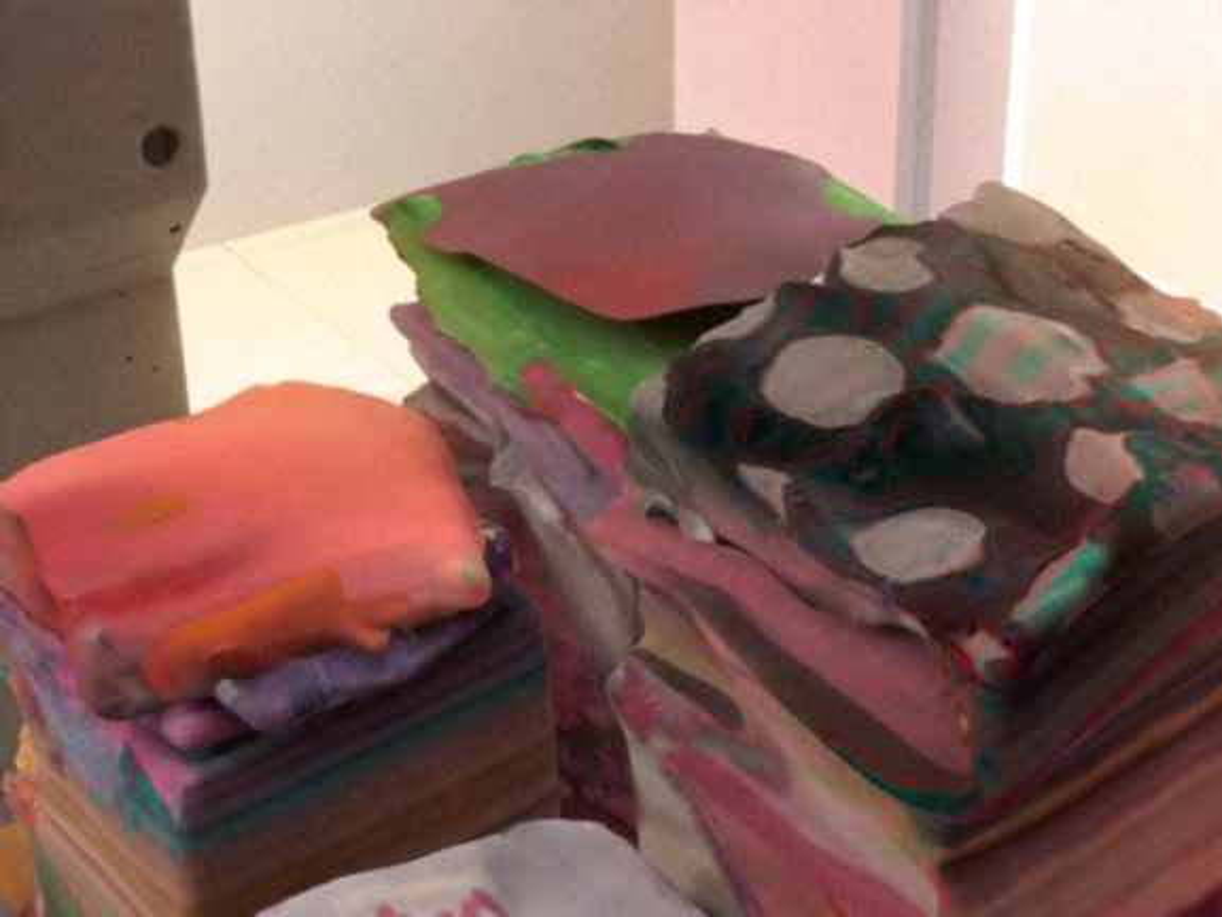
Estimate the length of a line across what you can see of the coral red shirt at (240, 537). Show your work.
True size ≈ 17.5 cm
Opposite edges: (51, 600), (455, 466)
Size in pixels = √((455 - 51)² + (600 - 466)²) = 426 px
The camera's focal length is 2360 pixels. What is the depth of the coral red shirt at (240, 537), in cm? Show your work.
Depth = focal length · true size / size in pixels = 2360 · 17.5 / 426 = 96.9 cm
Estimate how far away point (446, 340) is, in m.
1.04
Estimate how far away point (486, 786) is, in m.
0.97
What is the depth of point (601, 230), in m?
0.99
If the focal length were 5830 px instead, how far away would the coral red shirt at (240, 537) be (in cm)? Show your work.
Depth = focal length · true size / size in pixels = 5830 · 17.5 / 426 = 239.5 cm
